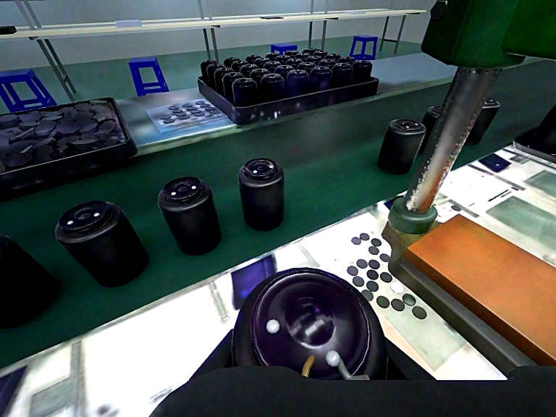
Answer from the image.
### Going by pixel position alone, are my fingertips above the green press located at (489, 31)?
No.

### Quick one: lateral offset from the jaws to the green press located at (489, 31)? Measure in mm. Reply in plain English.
The lateral move that lines the hand up with the green press located at (489, 31) is 133 mm right.

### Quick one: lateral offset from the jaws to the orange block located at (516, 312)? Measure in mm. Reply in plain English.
The lateral move that lines the hand up with the orange block located at (516, 312) is 188 mm right.

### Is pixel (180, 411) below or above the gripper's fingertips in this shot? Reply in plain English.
In the shot, pixel (180, 411) is below the gripper's fingertips.

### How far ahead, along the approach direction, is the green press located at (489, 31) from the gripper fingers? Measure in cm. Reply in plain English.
Looking down the gripper's axis, the fingertips are behind the green press located at (489, 31) by 8.9 cm.

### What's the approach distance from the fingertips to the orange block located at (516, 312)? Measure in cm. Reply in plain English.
The gripper's remaining advance to be level with the orange block located at (516, 312) is 7.0 cm.

